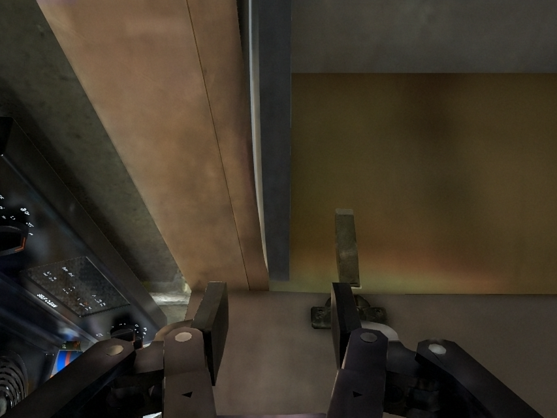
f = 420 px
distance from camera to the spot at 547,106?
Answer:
The camera is 0.470 metres from the spot at 547,106.
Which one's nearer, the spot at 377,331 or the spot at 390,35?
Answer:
The spot at 377,331, I think.
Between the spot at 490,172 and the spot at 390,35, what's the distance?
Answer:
Around 0.183 metres.
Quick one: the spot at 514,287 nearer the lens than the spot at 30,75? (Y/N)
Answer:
Y
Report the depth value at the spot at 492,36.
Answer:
Approximately 0.461 metres.
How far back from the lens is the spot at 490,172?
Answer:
It's 0.423 metres away.
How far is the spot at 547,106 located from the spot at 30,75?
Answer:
It's about 0.611 metres.
